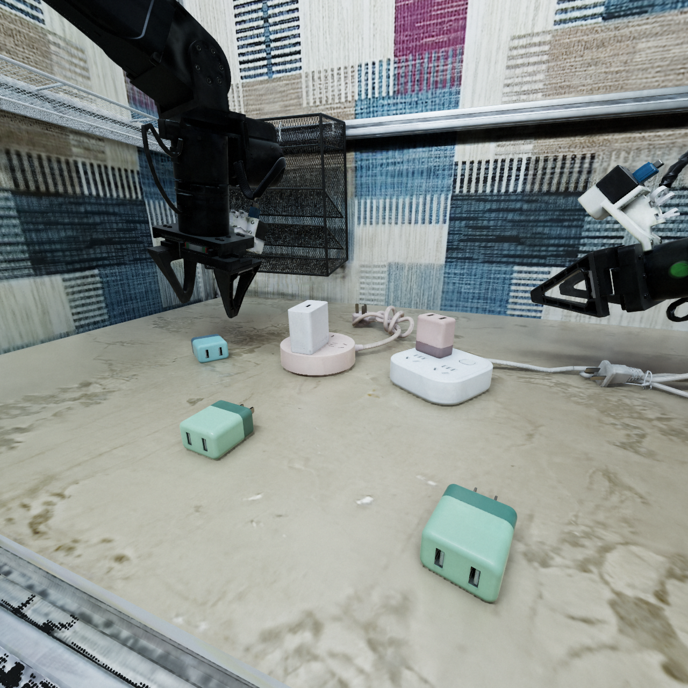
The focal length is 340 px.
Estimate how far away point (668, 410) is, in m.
0.349
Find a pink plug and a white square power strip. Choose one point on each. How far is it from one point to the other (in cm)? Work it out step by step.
Pink plug: pixel (441, 342), depth ~ 39.2 cm
White square power strip: pixel (466, 378), depth ~ 35.1 cm
Gap across the image ~ 4.1 cm
Depth gap = 39.2 - 35.1 = 4.1 cm
Total distance = sqrt(gap across the image**2 + depth gap**2) = sqrt(4.1**2 + 4.1**2) = 5.8 cm
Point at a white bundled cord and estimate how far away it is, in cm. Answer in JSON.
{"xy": [606, 371], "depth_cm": 38.9}
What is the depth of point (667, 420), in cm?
33.1
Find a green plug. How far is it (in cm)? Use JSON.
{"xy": [473, 559], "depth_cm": 16.7}
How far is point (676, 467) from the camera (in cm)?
26.6
